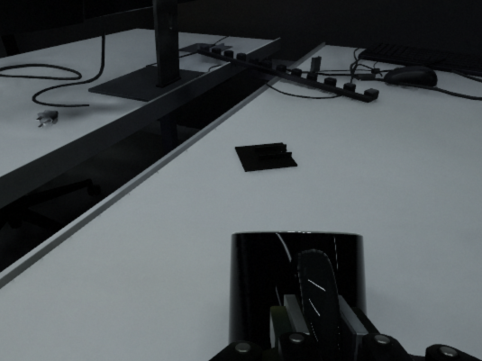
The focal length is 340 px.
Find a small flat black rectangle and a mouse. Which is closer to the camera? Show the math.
Small flat black rectangle: pixel (261, 157), depth ≈ 48.9 cm
Mouse: pixel (422, 77), depth ≈ 77.5 cm
Compare the depths: 48.9 < 77.5
Closer: small flat black rectangle
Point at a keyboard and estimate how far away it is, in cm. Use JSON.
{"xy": [410, 57], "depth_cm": 96.5}
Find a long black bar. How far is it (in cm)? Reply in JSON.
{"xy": [347, 92], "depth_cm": 72.1}
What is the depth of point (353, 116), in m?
0.642
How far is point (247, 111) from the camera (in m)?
0.663
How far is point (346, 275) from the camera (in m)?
0.177
